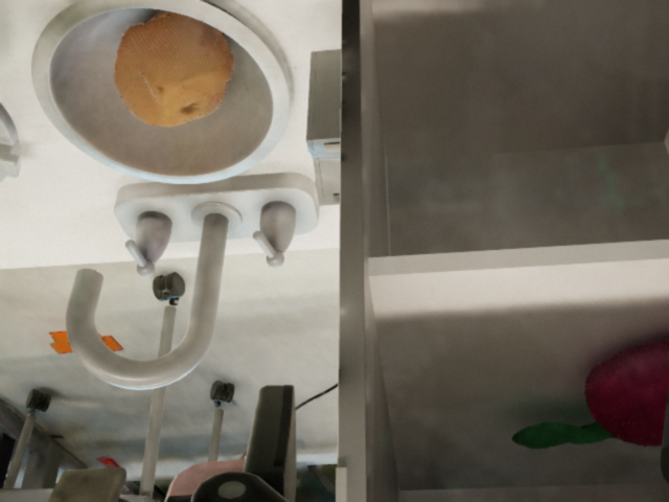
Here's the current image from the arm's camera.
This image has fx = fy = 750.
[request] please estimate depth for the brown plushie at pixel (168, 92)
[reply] Maybe 476 millimetres.
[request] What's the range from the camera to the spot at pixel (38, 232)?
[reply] 629 millimetres from the camera.
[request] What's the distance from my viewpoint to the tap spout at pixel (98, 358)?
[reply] I'd say 486 millimetres.
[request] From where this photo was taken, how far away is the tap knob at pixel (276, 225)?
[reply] It's about 558 millimetres away.
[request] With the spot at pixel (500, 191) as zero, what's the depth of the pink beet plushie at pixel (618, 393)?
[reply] Close to -305 millimetres.
